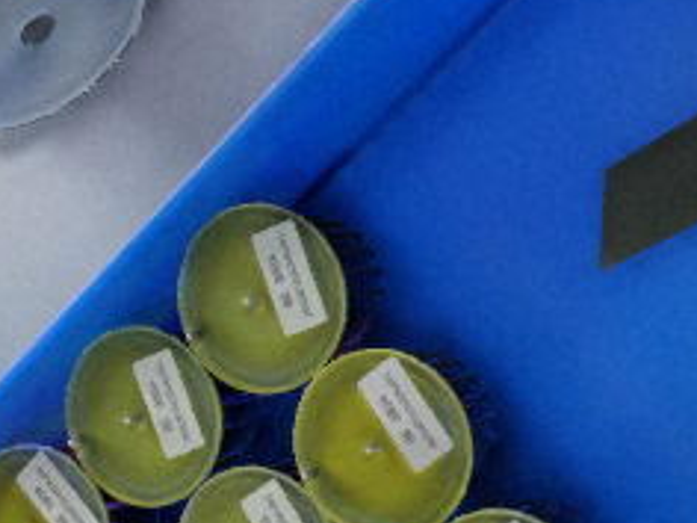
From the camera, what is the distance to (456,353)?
24.6 cm

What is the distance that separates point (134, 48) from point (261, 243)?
70 millimetres

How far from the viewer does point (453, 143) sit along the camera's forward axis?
244 millimetres

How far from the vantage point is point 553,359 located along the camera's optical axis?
23.7cm

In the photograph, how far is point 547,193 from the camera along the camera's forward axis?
0.773 feet

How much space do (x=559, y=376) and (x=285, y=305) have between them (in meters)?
0.06

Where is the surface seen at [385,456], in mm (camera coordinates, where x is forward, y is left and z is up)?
(226, -7, -36)

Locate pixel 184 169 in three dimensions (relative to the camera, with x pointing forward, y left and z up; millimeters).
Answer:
(277, 35, 20)

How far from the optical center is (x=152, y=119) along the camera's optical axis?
280mm

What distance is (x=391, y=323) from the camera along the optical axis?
0.25 m

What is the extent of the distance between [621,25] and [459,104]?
3.6 centimetres

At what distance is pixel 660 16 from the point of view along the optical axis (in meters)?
0.22

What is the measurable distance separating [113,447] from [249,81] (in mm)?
81

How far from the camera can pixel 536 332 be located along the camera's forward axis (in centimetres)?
23.8
